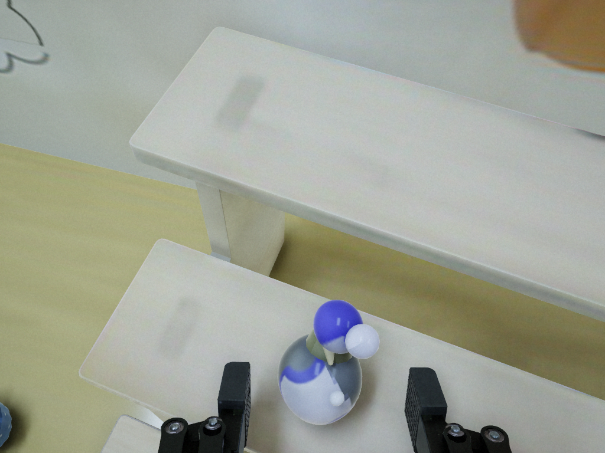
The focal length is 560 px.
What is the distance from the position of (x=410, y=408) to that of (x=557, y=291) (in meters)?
0.057

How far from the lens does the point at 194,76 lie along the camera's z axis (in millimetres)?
200

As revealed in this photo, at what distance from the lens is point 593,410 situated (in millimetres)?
202

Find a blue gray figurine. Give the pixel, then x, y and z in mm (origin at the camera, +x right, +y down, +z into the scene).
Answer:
(322,384), at (6, 47, 165)

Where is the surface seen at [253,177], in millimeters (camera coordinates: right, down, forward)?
(-16, -16, 179)

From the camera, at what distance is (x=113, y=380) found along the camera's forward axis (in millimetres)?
204

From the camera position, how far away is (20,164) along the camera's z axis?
1.263 feet

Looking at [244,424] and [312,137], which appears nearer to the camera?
[244,424]

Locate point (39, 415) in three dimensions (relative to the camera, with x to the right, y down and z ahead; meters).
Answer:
(-0.144, 0.104, 0.306)

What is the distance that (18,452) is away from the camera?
29.7 centimetres

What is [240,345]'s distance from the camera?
0.211 meters

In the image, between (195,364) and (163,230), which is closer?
(195,364)

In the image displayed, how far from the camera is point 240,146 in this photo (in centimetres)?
18.5

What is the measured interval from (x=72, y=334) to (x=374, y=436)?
207 millimetres

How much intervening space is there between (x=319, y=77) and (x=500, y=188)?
7.4cm

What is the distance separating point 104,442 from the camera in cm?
30.0

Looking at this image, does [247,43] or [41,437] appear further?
[41,437]

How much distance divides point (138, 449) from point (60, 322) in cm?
11.5
